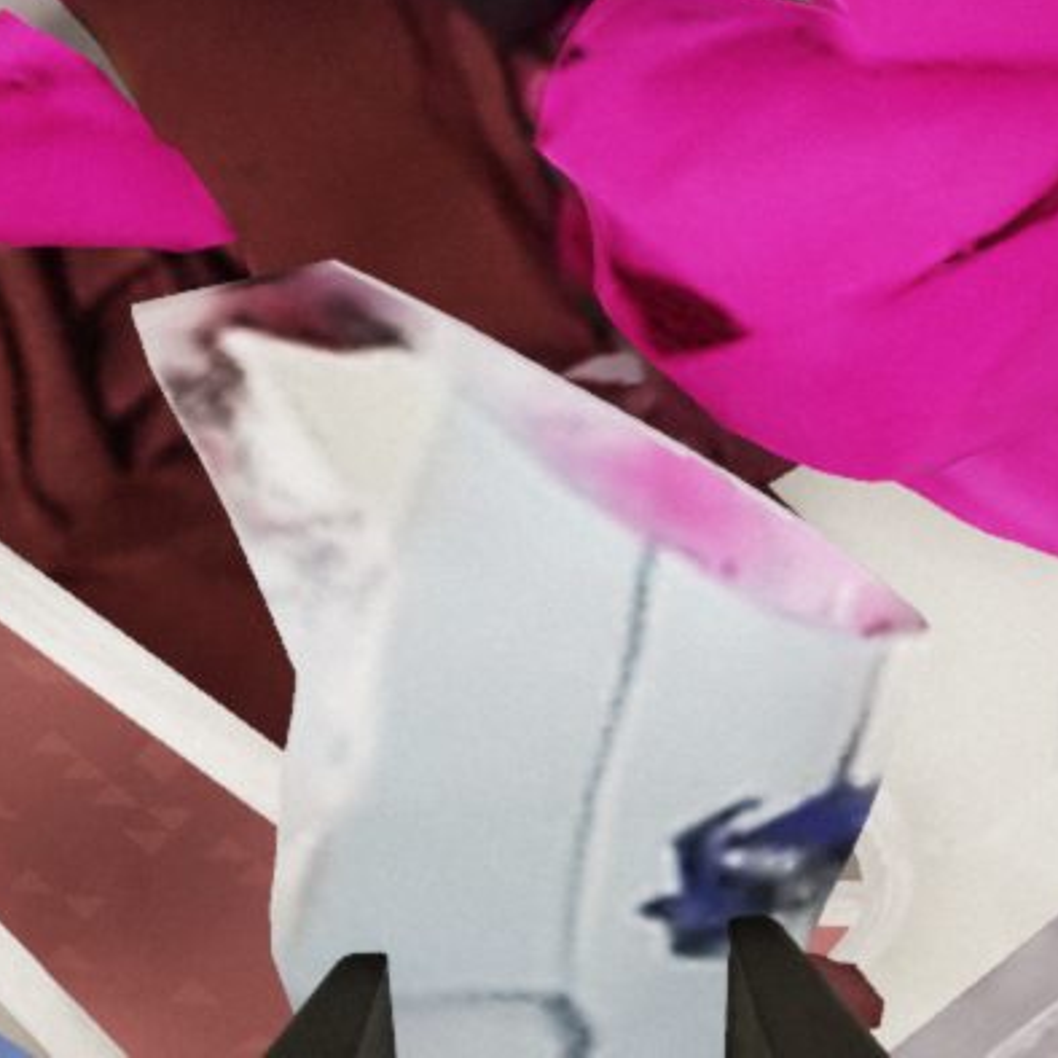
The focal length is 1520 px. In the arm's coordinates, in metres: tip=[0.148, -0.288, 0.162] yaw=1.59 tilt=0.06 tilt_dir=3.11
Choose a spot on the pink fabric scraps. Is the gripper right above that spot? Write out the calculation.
Pink fabric scraps: pixel (1019, 165)
Where the gripper would land: (556, 500)
Gap right in the image: about 0.047 m
Gap up in the image: about 0.047 m
Image right, in the arm's axes = (cos(yaw), sin(yaw)) = (cos(1.59), sin(1.59)) = (-0.019, 1.000)
Image up, in the arm's axes = (-sin(yaw), cos(yaw)) = (-1.000, -0.019)
Move = gap right * image right + gap up * image up = 0.047 * (-0.019, 1.000) + 0.047 * (-1.000, -0.019) = (-0.048, 0.046) m
New position = tip + move = (0.148, -0.288) + (-0.048, 0.046) = (0.100, -0.242) m
Distance to move = sqrt((-0.048)^2 + 0.046^2) = 0.066 m
Lined up (within 0.02 m)? 0.066 >= 0.02, so no
